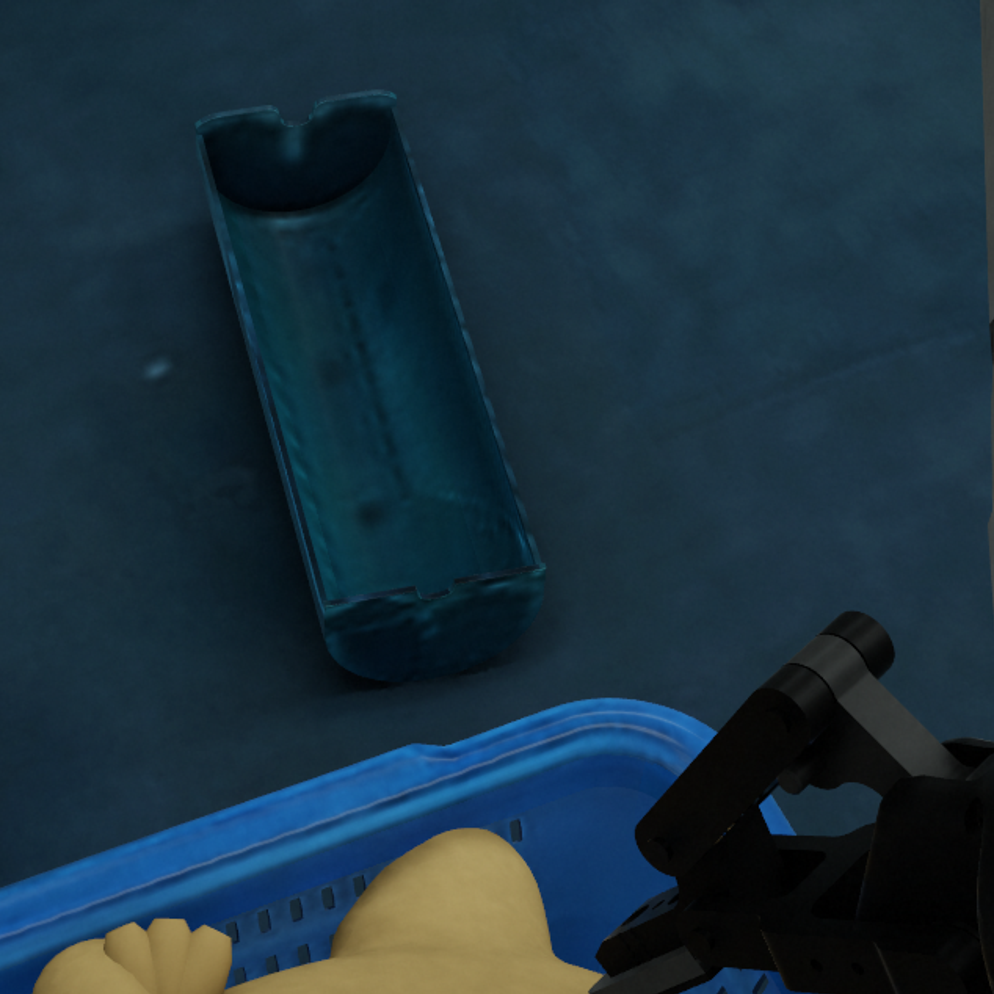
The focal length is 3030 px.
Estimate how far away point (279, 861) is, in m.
0.643
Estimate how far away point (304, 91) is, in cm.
91.3
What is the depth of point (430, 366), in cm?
84.0
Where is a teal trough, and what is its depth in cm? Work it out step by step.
Location: (453, 566)
Edges: (263, 412), (474, 355)
Span in pixels = √((474 - 263)² + (412 - 355)²) = 219 px
Actual span ≈ 6.0 cm
Distance from the camera = focal length × actual span / span in pixels = 3030 × 6.0 / 219 = 83.0 cm
